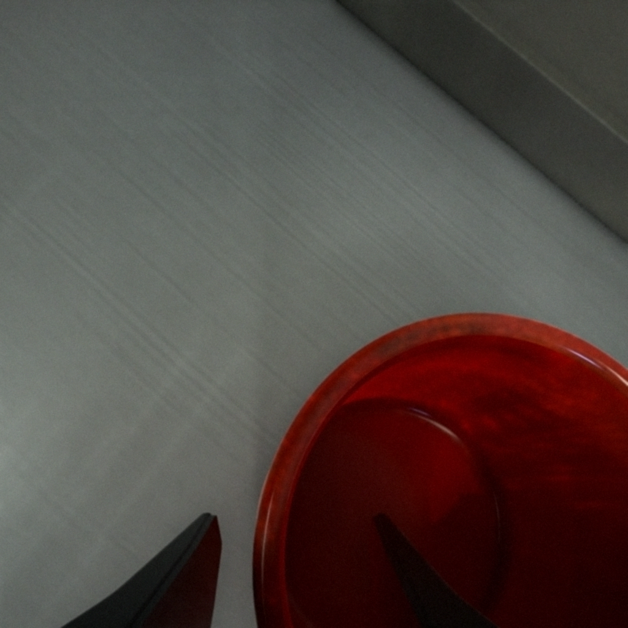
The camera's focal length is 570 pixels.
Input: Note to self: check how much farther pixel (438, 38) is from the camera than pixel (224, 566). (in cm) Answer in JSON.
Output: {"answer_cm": 4.5}
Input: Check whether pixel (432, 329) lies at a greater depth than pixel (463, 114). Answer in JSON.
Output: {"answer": false}
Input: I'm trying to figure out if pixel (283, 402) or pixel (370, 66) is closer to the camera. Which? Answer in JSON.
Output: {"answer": "pixel (283, 402)"}
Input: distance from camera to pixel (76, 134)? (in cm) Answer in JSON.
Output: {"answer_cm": 19.8}
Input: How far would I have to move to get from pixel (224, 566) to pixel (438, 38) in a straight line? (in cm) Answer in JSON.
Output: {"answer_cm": 19.5}
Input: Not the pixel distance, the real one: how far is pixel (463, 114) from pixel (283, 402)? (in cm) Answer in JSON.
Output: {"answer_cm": 13.5}
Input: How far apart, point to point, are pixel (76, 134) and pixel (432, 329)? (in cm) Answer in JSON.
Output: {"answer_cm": 15.2}
